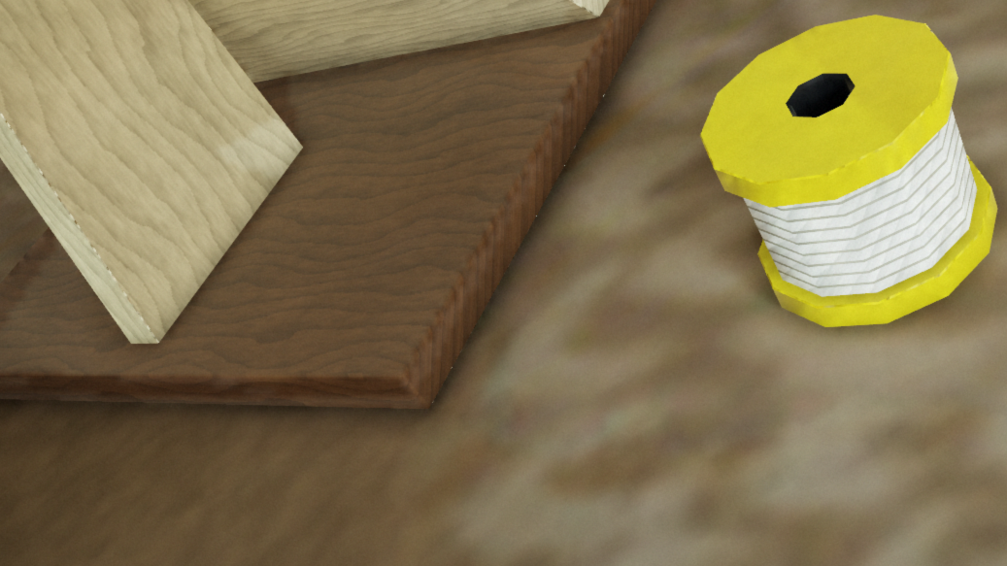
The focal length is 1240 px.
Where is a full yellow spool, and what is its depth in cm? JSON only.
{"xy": [884, 216], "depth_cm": 22.1}
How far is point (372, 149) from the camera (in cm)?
34.9
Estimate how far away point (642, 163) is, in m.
0.31
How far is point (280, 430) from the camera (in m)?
0.30
